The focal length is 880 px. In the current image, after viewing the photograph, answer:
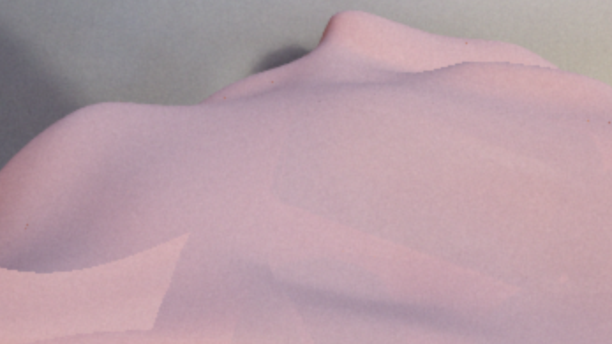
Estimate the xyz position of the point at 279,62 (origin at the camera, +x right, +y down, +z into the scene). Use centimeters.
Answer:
(-0.8, -3.5, 28.1)

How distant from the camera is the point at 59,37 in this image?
28.2 centimetres

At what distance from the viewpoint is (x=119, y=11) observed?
281mm

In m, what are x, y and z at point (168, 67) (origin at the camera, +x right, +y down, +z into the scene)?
(-0.044, -0.033, 0.282)

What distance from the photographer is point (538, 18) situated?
0.913ft

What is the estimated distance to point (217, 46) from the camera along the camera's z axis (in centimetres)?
28.1

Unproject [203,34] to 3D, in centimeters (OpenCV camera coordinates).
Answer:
(-3.2, -4.4, 28.1)

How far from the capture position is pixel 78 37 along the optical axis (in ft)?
0.924

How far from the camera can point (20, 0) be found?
0.281 meters

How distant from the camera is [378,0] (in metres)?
0.279

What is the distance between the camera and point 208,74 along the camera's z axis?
282mm

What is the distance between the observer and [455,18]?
27.9 centimetres
